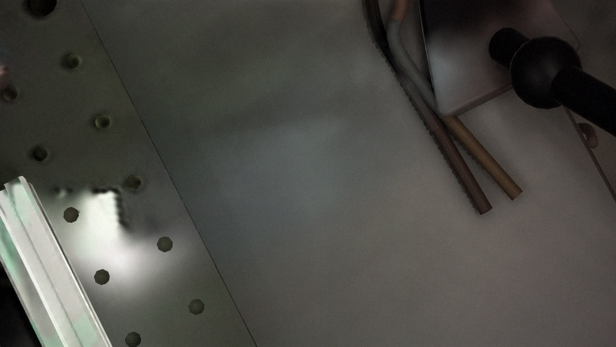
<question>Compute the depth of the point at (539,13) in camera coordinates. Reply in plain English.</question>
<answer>I'd estimate 764 millimeters.</answer>
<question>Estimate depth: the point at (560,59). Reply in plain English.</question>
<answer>The point at (560,59) sits about 726 millimeters away.</answer>
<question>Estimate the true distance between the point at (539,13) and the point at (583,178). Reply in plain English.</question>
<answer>I'd say 62 millimeters.</answer>
